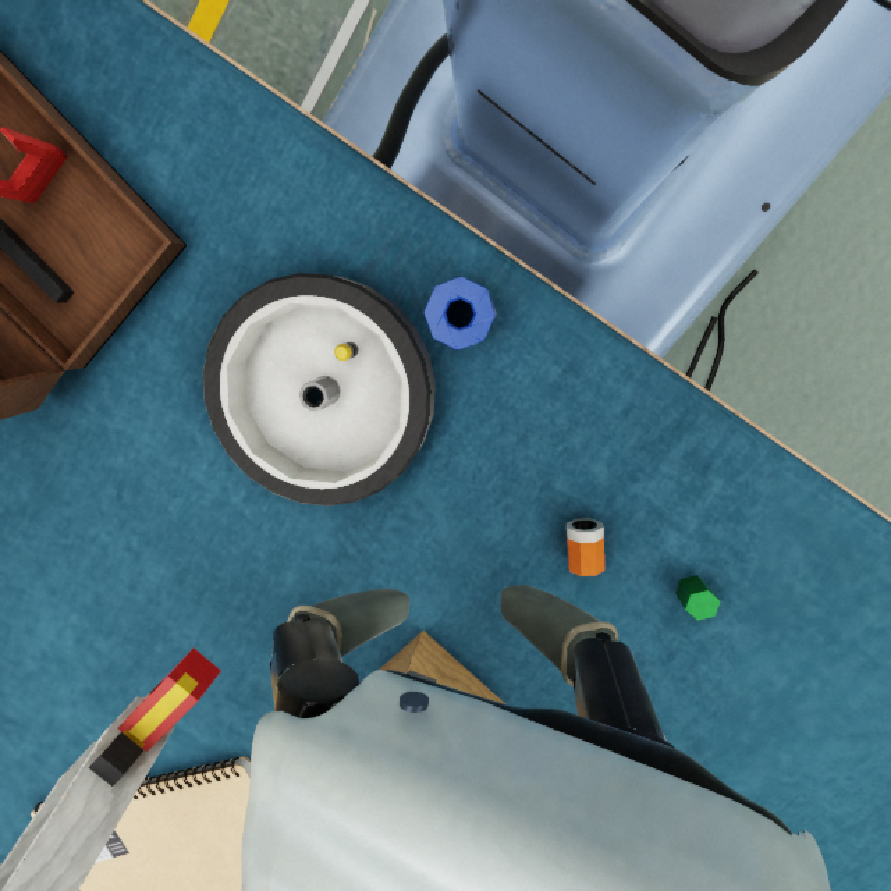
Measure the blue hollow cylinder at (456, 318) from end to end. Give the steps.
Real size ≈ 3.5 cm
Edges: (444, 343), (475, 282)
Apparent size = √((475 − 444)² + (343 − 282)²) = 68 px
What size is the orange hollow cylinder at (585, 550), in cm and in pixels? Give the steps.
Real size ≈ 3.7 cm
Edges: (585, 517), (585, 576)
Apparent size = 576 − 517 = 59 px
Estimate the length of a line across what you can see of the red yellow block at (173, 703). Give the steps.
Real size ≈ 1.6 cm
Edges: (156, 686), (184, 714)
Apparent size = √((184 − 156)² + (714 − 686)²) = 40 px
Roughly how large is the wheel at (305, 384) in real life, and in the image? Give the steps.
Real size ≈ 14.0 cm
Edges: (207, 349), (428, 428)
Apparent size = √((428 − 207)² + (428 − 349)²) = 235 px
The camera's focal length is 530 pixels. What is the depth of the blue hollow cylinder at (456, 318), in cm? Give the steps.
Distance = focal length × real size ÷ apparent size = 530 × 3.5 ÷ 68 = 27.3 cm
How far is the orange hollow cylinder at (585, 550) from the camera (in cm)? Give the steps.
Distance = focal length × real size ÷ apparent size = 530 × 3.7 ÷ 59 = 33.2 cm
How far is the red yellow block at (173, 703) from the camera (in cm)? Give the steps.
Distance = focal length × real size ÷ apparent size = 530 × 1.6 ÷ 40 = 21.2 cm
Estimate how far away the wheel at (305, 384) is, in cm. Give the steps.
Distance = focal length × real size ÷ apparent size = 530 × 14.0 ÷ 235 = 31.6 cm
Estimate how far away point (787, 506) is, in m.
0.334
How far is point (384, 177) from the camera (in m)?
0.311
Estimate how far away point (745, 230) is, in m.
0.770
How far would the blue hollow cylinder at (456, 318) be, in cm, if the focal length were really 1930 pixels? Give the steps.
Distance = focal length × real size ÷ apparent size = 1930 × 3.5 ÷ 68 = 99.3 cm
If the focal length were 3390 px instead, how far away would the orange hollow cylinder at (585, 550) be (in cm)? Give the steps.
Distance = focal length × real size ÷ apparent size = 3390 × 3.7 ÷ 59 = 212.6 cm
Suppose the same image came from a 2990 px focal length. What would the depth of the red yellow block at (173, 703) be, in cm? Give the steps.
Distance = focal length × real size ÷ apparent size = 2990 × 1.6 ÷ 40 = 119.6 cm
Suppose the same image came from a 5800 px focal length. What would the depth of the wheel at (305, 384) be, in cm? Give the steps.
Distance = focal length × real size ÷ apparent size = 5800 × 14.0 ÷ 235 = 345.5 cm
